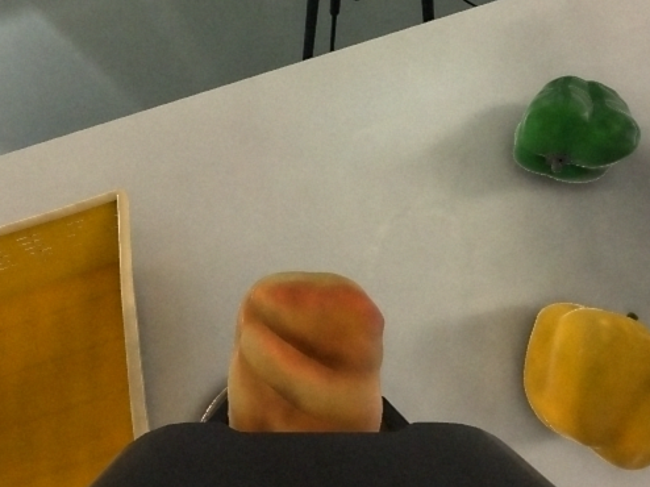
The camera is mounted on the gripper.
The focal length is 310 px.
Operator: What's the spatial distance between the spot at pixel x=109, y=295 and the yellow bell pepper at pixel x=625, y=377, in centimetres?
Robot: 39.4cm
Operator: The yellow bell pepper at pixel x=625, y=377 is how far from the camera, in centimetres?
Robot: 21.0cm
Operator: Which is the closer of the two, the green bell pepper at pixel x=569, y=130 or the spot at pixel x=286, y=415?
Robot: The spot at pixel x=286, y=415
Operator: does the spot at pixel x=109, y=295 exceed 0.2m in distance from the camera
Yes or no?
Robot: Yes
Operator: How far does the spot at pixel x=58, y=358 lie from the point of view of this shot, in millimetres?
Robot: 277mm
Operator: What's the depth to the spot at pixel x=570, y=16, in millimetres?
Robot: 340mm
